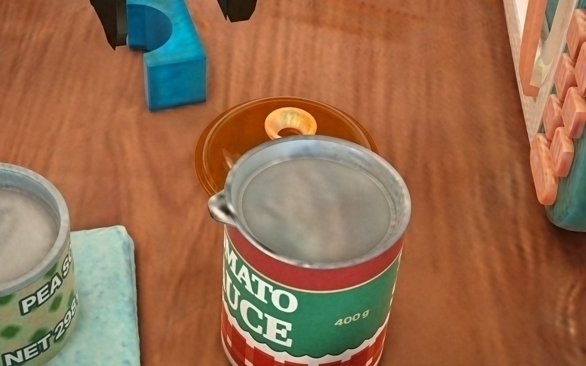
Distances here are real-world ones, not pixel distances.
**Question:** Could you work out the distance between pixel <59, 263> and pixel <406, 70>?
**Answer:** 24 cm

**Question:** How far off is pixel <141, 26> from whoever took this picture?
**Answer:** 58 cm

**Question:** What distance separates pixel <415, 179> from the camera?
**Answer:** 54 cm

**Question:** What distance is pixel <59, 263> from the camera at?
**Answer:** 42 cm

